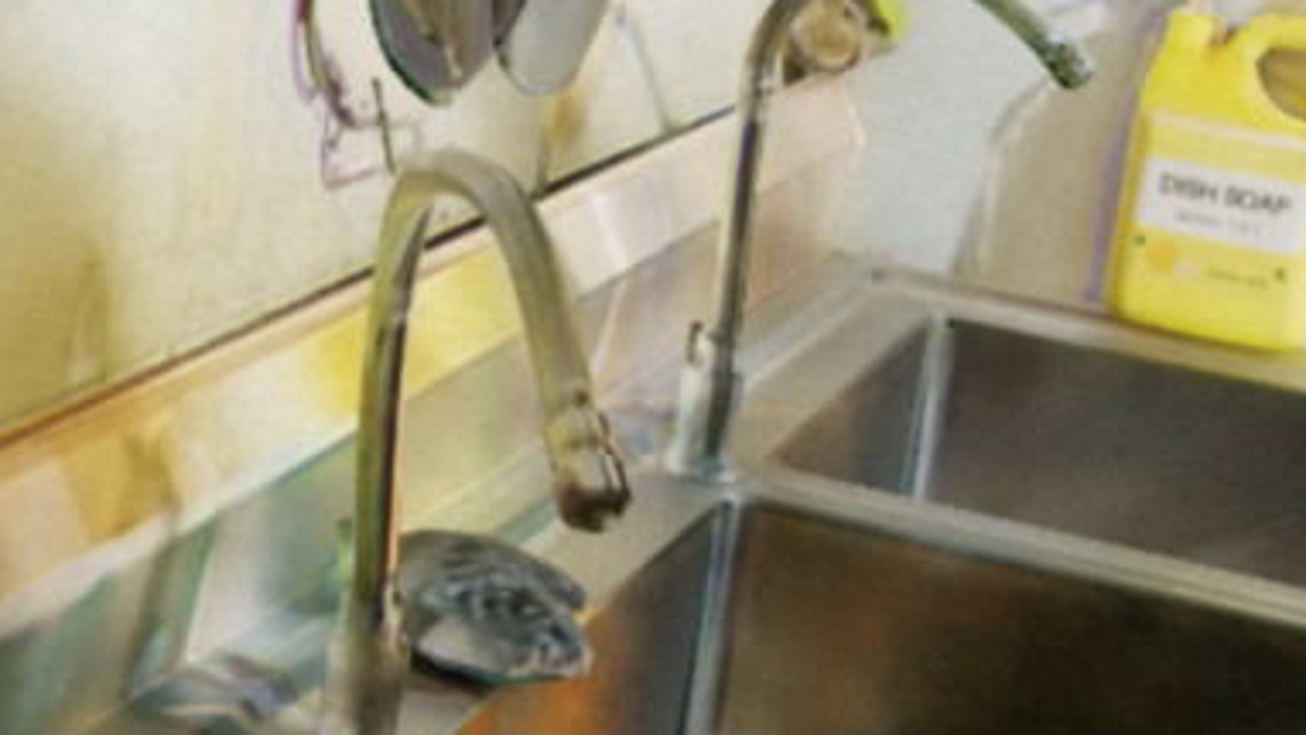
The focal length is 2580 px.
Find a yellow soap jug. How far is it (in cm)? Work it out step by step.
Pixel: (1218, 189)
Opposite edges: (1196, 334), (1260, 17)
Size in pixels = sqrt((1260 - 1196)^2 + (334 - 17)^2) = 323 px
Actual size ≈ 22.7 cm
Distance from the camera = focal length * actual size / size in pixels = 2580 * 22.7 / 323 = 181.3 cm
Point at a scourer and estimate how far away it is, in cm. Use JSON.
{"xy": [476, 582], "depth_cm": 114.5}
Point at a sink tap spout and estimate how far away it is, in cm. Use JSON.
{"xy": [606, 487], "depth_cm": 77.2}
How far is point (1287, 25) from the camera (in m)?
1.80
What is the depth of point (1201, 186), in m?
1.81
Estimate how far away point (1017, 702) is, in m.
1.37
